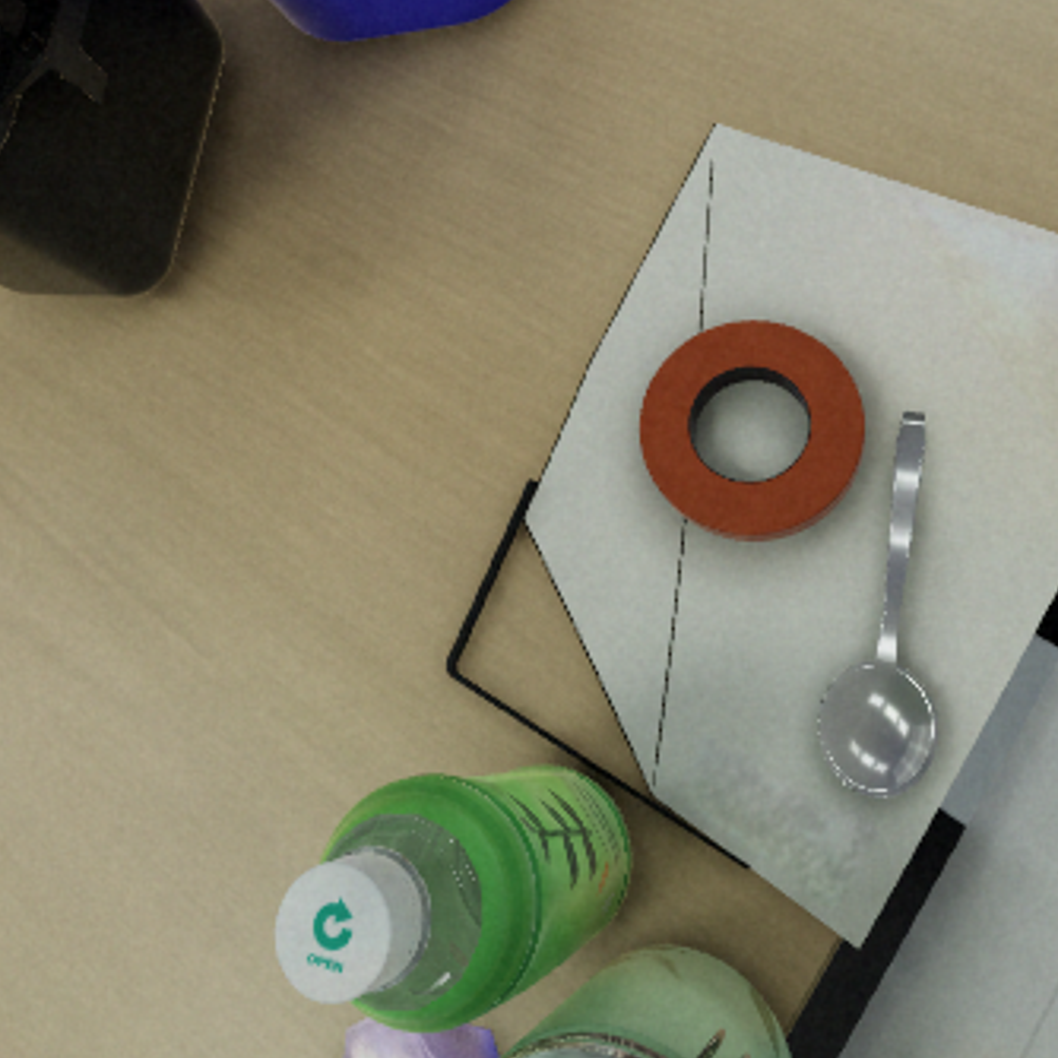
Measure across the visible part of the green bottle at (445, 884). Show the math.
True size ≈ 7.2 cm
Edges: (374, 789), (525, 990)
Apparent size = √((525 − 374)² + (990 − 789)²) = 251 px
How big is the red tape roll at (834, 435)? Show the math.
True size ≈ 9.0 cm
Edges: (640, 430), (863, 430)
Apparent size = 863 − 640 = 223 px
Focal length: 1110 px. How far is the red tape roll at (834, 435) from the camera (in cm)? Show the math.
Depth = focal length × true size ÷ apparent size = 1110 × 9.0 ÷ 223 = 44.8 cm
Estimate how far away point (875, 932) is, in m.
1.052
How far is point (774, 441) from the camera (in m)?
0.471
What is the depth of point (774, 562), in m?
0.455
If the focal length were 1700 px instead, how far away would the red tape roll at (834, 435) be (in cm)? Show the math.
Depth = focal length × true size ÷ apparent size = 1700 × 9.0 ÷ 223 = 68.6 cm
